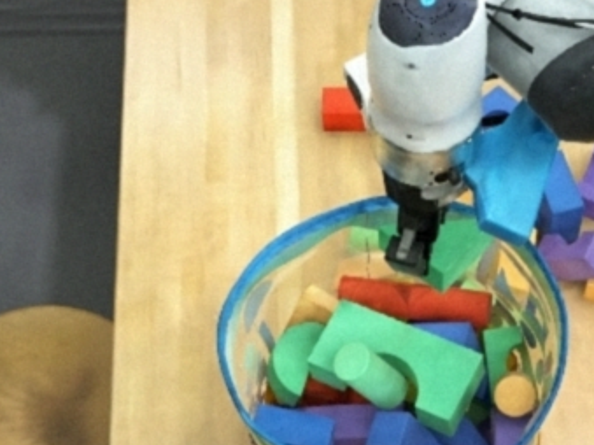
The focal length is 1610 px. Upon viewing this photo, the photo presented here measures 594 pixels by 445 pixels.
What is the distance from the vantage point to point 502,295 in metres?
1.578

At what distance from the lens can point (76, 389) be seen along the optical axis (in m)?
2.107

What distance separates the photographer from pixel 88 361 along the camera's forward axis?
212.6 centimetres

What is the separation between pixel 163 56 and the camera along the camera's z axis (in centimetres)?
192.7

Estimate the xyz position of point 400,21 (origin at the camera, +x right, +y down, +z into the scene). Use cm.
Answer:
(7.2, -13.9, 111.6)

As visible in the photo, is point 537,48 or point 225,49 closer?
point 537,48

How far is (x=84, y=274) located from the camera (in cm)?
297.1

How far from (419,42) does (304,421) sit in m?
0.520

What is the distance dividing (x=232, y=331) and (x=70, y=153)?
67.02 inches

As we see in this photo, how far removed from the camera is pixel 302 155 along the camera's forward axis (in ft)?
6.066

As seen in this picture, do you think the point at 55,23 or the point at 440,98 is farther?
the point at 55,23

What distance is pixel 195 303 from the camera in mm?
1764

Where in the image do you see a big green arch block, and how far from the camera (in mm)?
(440, 409), 1494 mm

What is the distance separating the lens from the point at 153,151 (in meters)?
1.863

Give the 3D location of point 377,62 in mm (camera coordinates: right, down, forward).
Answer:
(57, -114, 1145)

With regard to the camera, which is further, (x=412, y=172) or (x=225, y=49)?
(x=225, y=49)

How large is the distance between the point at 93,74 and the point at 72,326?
3.733ft

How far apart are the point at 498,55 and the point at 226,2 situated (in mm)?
834
